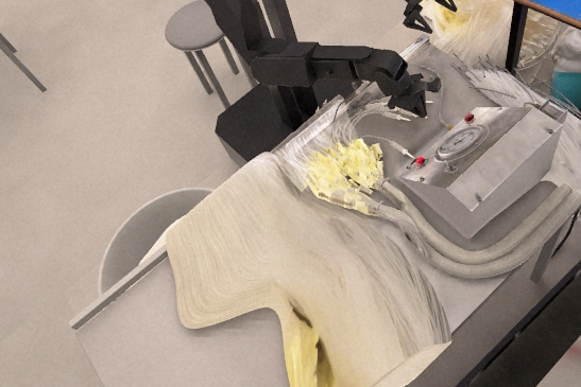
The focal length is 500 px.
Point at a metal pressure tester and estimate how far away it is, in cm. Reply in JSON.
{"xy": [505, 157], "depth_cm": 98.2}
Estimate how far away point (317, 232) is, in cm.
119.0
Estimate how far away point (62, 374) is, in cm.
198.5
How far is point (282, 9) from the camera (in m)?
1.68
